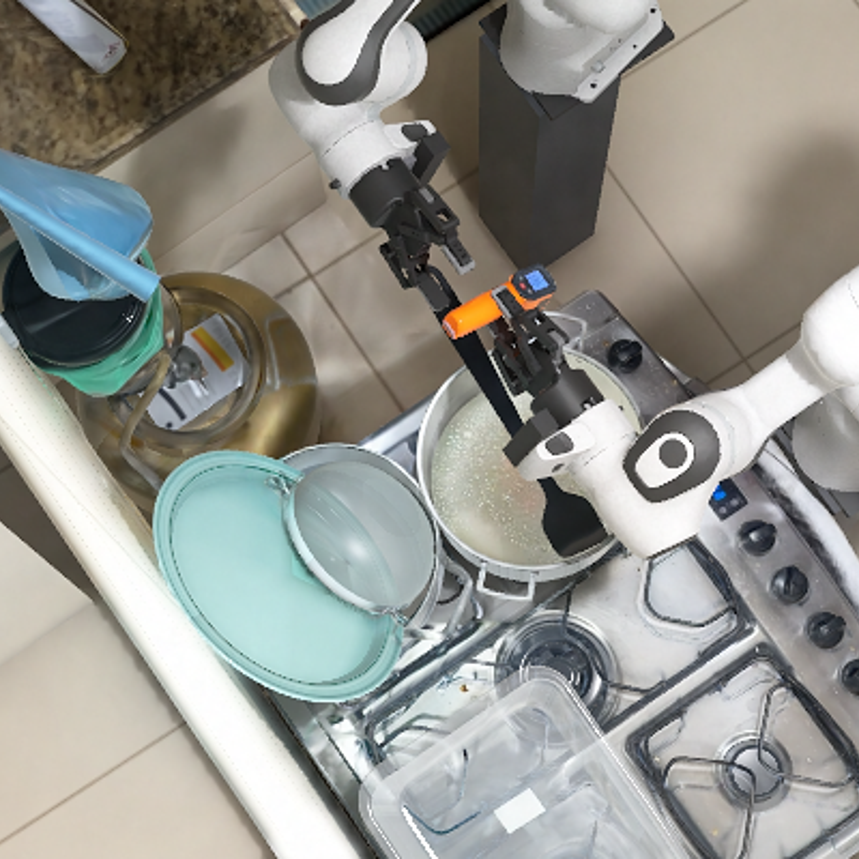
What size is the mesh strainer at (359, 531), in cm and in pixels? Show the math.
Actual size: about 18.9 cm
Edge pixels: (335, 462), (388, 609)
Apparent size = sqrt((388 - 335)^2 + (609 - 462)^2) = 156 px
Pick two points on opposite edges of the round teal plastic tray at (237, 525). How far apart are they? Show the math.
Actual size: about 34.1 cm
Edge pixels: (188, 459), (348, 699)
Apparent size = sqrt((348 - 188)^2 + (699 - 459)^2) = 288 px
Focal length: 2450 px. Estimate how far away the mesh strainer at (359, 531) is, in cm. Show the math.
Distance from the camera = focal length * actual size / apparent size = 2450 * 18.9 / 156 = 296.8 cm
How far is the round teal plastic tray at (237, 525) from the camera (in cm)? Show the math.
Distance from the camera = focal length * actual size / apparent size = 2450 * 34.1 / 288 = 290.1 cm
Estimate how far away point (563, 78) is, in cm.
324.2
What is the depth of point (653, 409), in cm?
315.0
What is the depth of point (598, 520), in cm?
305.2
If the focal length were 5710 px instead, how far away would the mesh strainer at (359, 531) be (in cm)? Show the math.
Distance from the camera = focal length * actual size / apparent size = 5710 * 18.9 / 156 = 691.8 cm
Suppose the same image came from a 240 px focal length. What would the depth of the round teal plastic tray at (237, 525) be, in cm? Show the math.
Distance from the camera = focal length * actual size / apparent size = 240 * 34.1 / 288 = 28.4 cm
